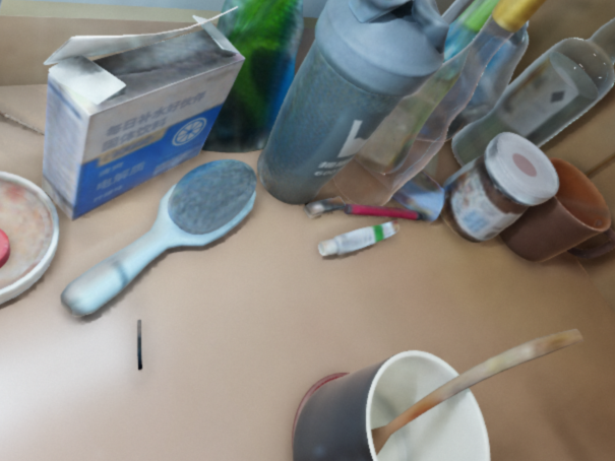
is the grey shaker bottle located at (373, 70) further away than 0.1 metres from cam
Yes.
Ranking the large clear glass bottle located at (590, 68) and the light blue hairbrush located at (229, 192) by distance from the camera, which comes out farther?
The large clear glass bottle.
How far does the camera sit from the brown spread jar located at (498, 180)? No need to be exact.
Around 0.45 metres.
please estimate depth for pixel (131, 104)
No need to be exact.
Around 0.27 metres.
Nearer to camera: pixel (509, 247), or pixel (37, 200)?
Pixel (37, 200).
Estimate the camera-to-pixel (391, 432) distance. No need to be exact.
Around 0.32 metres.
